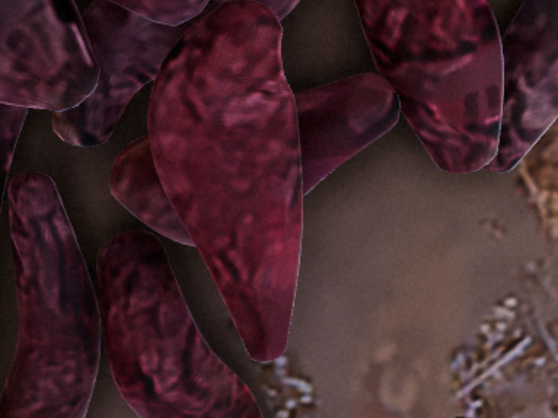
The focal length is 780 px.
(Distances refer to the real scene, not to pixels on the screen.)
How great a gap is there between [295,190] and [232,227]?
0.057 feet

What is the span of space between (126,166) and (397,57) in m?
0.07

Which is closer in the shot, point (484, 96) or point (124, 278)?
point (484, 96)

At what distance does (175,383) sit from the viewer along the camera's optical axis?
20.9cm

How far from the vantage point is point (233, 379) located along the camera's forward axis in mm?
224

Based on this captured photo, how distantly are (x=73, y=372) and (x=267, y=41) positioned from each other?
0.11 m

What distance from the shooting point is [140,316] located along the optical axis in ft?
0.68

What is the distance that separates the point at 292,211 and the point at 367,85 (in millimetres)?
37

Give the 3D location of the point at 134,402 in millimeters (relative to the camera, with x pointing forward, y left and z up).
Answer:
(212, 39, -52)

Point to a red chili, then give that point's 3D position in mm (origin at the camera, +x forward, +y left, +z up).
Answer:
(244,156), at (181, 8, 12)

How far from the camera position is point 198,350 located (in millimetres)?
212

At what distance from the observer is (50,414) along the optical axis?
0.748 feet

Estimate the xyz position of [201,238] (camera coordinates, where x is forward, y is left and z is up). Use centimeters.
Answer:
(18.6, 1.8, -0.7)

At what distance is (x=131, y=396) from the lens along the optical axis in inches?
8.32

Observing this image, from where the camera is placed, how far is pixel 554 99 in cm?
19.5

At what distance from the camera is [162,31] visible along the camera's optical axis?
0.18m

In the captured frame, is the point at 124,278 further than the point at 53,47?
Yes
